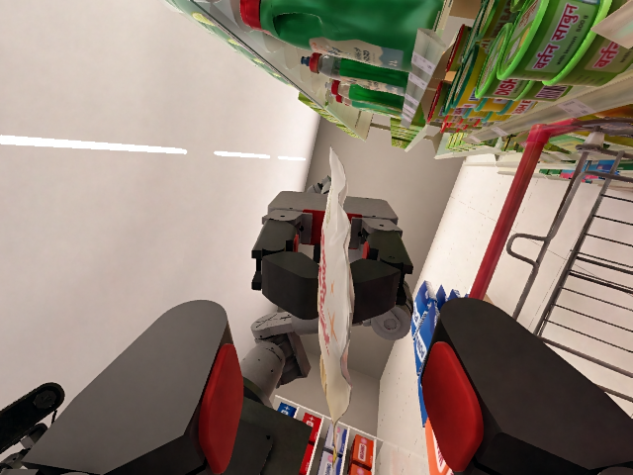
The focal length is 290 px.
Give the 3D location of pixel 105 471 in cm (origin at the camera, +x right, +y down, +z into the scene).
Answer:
(-4.6, 5.1, 6.3)

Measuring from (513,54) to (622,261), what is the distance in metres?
1.570

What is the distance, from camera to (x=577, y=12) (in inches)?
13.65

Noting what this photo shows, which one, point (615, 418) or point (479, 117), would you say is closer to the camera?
point (615, 418)

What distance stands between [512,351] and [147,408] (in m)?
0.105

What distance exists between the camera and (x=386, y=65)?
1.621 ft

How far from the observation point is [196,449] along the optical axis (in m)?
0.074

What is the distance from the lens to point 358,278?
22.2cm

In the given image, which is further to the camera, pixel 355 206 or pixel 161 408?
pixel 355 206

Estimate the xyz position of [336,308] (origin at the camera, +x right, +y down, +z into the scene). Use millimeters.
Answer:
(8, 26, 108)

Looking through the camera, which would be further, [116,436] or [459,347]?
[459,347]

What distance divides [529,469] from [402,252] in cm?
20.8

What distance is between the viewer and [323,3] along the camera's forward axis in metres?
0.430

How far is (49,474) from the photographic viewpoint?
67 mm

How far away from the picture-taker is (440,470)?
122.4 centimetres

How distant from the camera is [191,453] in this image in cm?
7.4

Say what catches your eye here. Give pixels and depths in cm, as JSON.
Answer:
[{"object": "shopping cart", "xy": [520, 185], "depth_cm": 53.5}, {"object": "green tub", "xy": [548, 35], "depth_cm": 35.9}]

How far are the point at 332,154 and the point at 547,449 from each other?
148 mm
